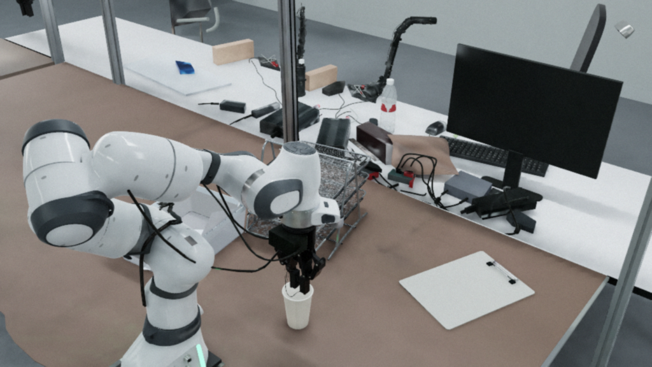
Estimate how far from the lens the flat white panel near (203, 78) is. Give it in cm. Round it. 307
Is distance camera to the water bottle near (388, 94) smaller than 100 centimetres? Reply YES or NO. NO
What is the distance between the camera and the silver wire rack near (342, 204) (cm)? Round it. 183
